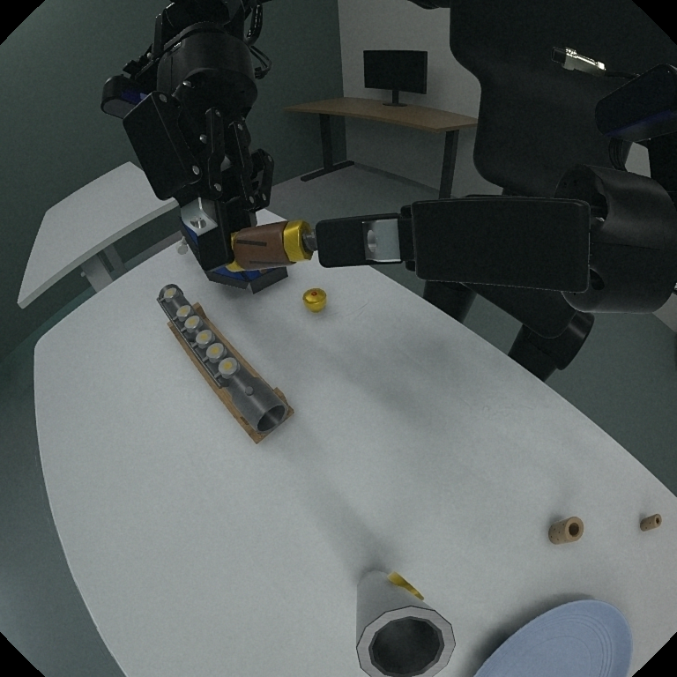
Determine the distance from the point at 571,494 to the grey tube at 383,626.
1: 24 in
2: 12 in
2
Can you tell if the point at 63,229 is more than 70 in away from the camera?
1: No
2: Yes
1
depth of the point at 243,567
1: 9 in
2: 6 in
1
I'd like the distance from the camera to the point at 420,435.
1: 12 in
2: 6 in
3: 3 in
4: 2 in
1
What's the range from the camera to the point at 301,365?
1: 14 in
2: 25 in
3: 42 in
1
So how far away from us is the point at 239,643 in this picture?
1: 7 in
2: 12 in
1
Check whether the distance from the camera to the grey tube at 383,626 exceeds 5 in.
1: No
2: Yes
1
